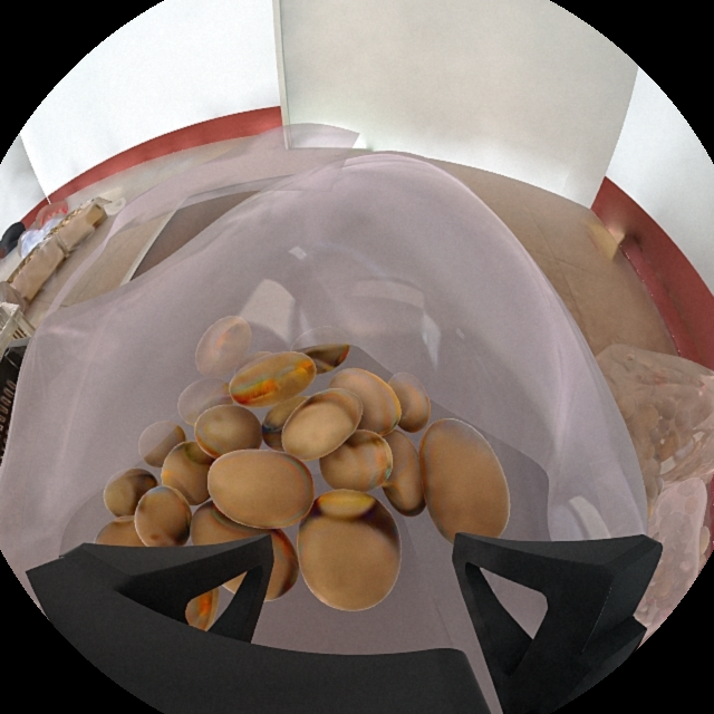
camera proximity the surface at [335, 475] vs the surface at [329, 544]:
The surface at [329, 544]
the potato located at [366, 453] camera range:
0.150 meters
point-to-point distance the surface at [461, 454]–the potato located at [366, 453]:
0.057 meters
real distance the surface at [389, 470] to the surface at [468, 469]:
0.046 meters
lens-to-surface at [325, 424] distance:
0.152 meters
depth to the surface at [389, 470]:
0.153 meters
